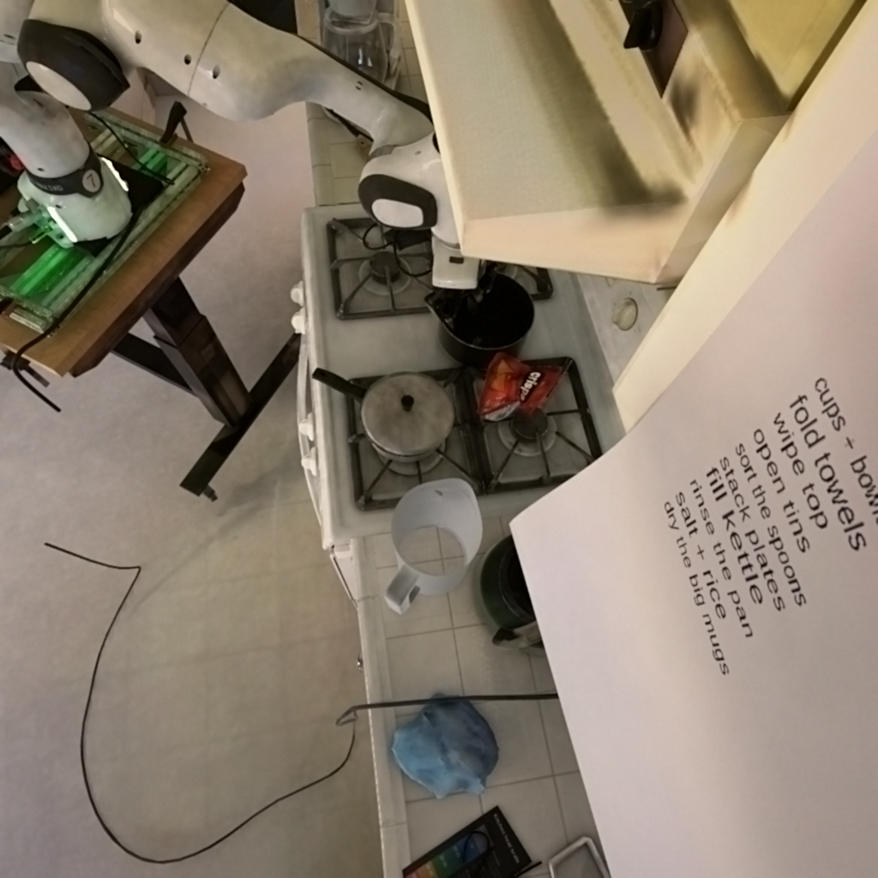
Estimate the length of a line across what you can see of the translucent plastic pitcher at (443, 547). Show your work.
Physical size ~ 13.2 cm
Endpoints: (393, 543), (477, 551)
Apparent size = sqrt((477 - 393)**2 + (551 - 543)**2) = 84 px
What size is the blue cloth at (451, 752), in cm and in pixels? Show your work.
Physical size ~ 13.0 cm
Endpoints: (417, 715), (484, 789)
Apparent size = sqrt((484 - 417)**2 + (789 - 715)**2) = 100 px
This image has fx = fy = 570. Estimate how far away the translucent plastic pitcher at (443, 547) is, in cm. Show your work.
Depth = focal length * physical size / apparent size = 570 * 13.2 / 84 = 89.6 cm
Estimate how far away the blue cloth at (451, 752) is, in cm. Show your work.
Depth = focal length * physical size / apparent size = 570 * 13.0 / 100 = 74.1 cm
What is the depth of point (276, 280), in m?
2.321
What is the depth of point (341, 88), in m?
0.744
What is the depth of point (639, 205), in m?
0.391
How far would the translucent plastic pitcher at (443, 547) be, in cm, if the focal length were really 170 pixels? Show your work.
Depth = focal length * physical size / apparent size = 170 * 13.2 / 84 = 26.7 cm
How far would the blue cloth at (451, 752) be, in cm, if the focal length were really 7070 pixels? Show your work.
Depth = focal length * physical size / apparent size = 7070 * 13.0 / 100 = 919.1 cm
